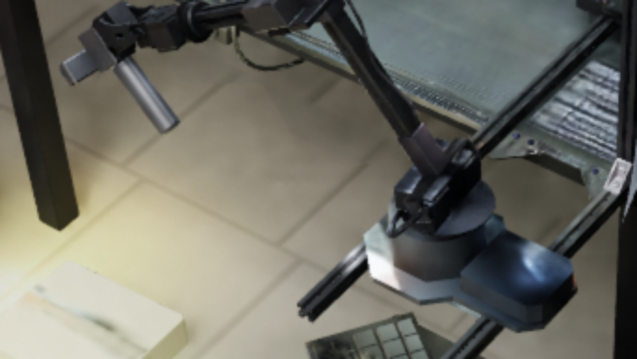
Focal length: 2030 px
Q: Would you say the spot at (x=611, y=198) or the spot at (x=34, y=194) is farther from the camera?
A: The spot at (x=34, y=194)
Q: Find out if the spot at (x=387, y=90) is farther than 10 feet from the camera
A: No
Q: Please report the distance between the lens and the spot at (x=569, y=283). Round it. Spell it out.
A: Seven feet
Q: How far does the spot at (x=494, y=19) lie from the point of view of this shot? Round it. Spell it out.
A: Eight feet
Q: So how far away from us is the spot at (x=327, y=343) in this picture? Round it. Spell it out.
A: Eight feet
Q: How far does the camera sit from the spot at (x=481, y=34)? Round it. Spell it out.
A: Eight feet
